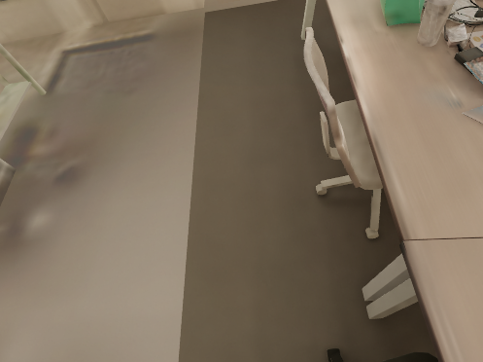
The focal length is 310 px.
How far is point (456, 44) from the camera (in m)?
1.110
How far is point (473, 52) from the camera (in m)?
1.059
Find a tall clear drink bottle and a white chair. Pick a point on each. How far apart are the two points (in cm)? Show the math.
Tall clear drink bottle: at (431, 27), depth ≈ 107.7 cm
White chair: at (344, 116), depth ≈ 138.3 cm
Gap across the image ≈ 34.8 cm
Depth gap = 138.3 − 107.7 = 30.6 cm
Distance = √(gap across the image² + depth gap²) = √(34.8² + 30.6²) = 46.3 cm
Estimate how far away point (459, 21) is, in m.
1.184
